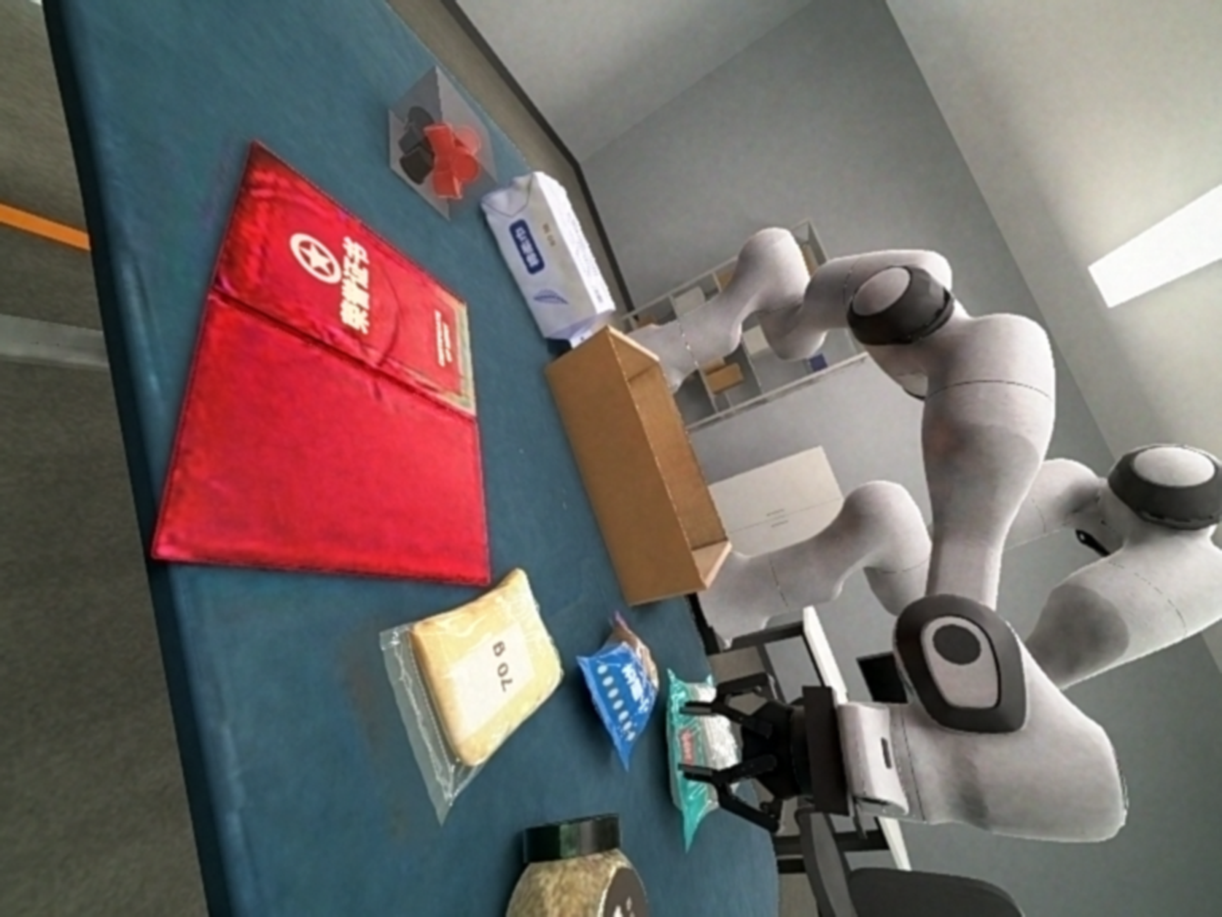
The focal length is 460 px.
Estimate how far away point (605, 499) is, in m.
0.625
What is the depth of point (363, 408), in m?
0.338
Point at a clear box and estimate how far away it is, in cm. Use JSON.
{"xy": [451, 175], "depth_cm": 51.9}
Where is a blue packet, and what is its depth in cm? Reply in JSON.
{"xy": [621, 686], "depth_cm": 44.0}
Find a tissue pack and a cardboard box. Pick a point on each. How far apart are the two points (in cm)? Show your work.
Tissue pack: pixel (513, 212), depth ≈ 64.4 cm
Cardboard box: pixel (653, 507), depth ≈ 59.8 cm
Offset across the image ≈ 45.0 cm
Depth offset = 64.4 - 59.8 = 4.6 cm
Distance = √(offset across the image² + depth offset²) = √(45.0² + 4.6²) = 45.2 cm
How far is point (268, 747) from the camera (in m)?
0.221
